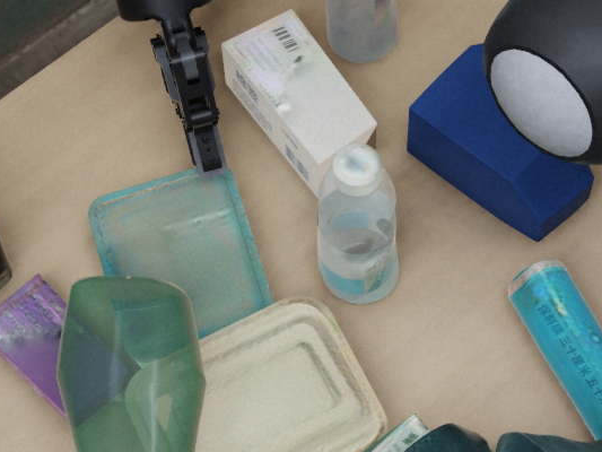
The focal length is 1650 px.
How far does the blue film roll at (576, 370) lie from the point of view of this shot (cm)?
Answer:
115.0
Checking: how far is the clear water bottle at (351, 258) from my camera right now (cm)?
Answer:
115.1
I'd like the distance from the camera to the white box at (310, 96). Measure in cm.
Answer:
124.6
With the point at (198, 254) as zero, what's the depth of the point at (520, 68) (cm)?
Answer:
-38.2
